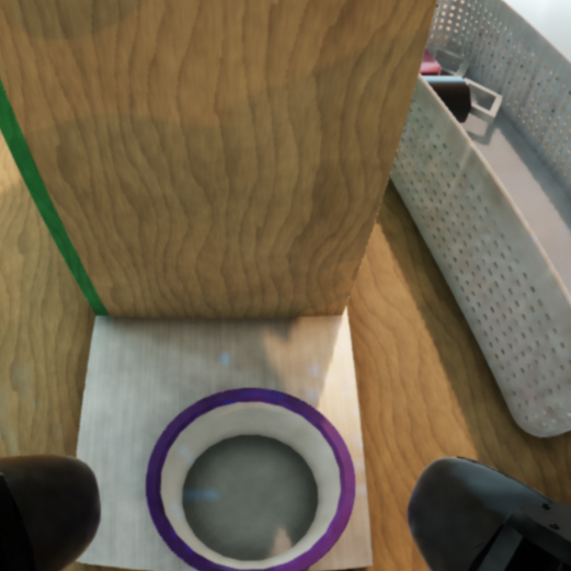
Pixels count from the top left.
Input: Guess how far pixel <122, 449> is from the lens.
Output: I'd estimate 147 mm.
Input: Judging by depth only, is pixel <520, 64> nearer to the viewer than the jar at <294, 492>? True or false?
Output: false
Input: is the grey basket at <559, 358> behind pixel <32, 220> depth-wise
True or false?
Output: false
